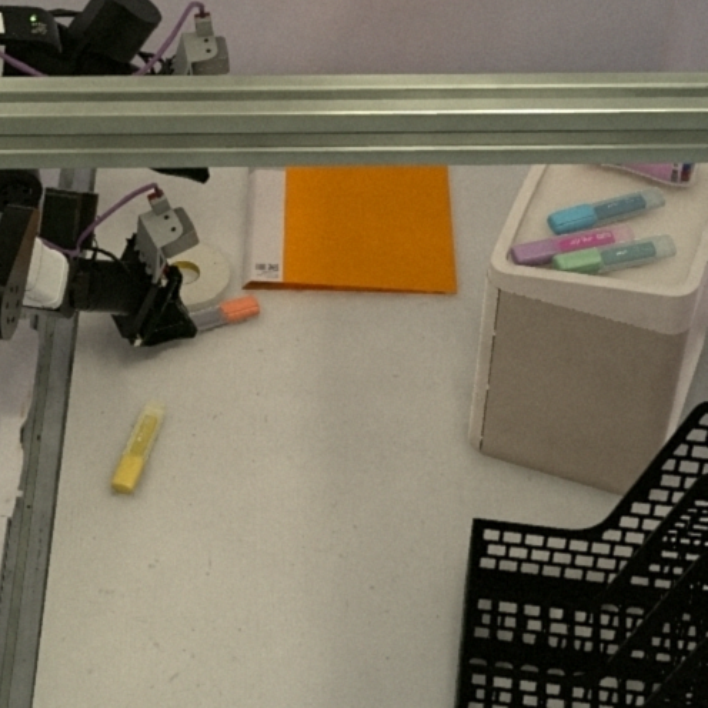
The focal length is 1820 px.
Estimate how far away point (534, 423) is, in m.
1.830
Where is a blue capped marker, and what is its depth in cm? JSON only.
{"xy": [610, 211], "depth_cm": 177.8}
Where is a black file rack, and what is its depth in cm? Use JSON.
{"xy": [658, 671], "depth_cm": 167.8}
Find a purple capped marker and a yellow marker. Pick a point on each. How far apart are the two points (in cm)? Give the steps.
Purple capped marker: pixel (573, 241), depth ≈ 174.2 cm
Yellow marker: pixel (150, 414), depth ≈ 190.9 cm
Gap in the image plane ≈ 45.1 cm
Depth gap = 190.9 - 174.2 = 16.7 cm
Total distance = √(gap in the image plane² + depth gap²) = √(45.1² + 16.7²) = 48.1 cm
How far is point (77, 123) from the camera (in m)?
0.786
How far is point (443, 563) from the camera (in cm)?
178.1
